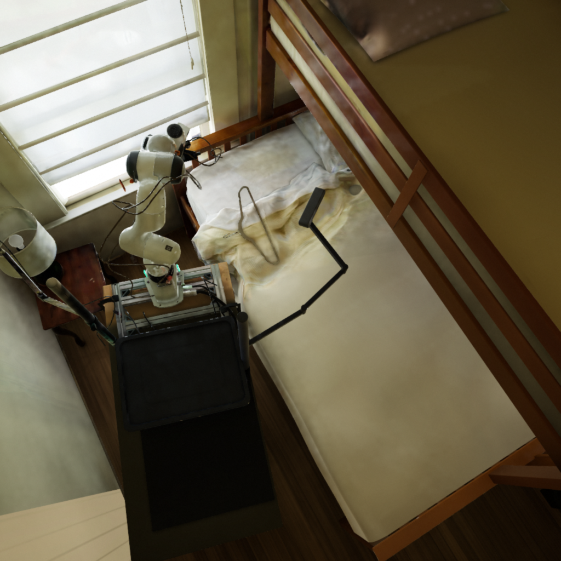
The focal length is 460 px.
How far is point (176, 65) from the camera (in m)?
2.035
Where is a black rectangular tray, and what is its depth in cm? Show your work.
Location: (215, 370)
Edge pixels: (169, 327), (188, 418)
Span in pixels = sqrt((188 - 169)^2 + (418 - 327)^2) = 93 px
True span ≈ 38.9 cm
Depth = focal length * true span / span in pixels = 460 * 38.9 / 93 = 192.4 cm
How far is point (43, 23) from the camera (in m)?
1.592
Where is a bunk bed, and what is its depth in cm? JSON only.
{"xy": [520, 395], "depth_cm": 148.0}
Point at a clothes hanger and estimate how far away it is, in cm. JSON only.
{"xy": [240, 228], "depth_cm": 231.2}
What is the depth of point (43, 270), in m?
2.251
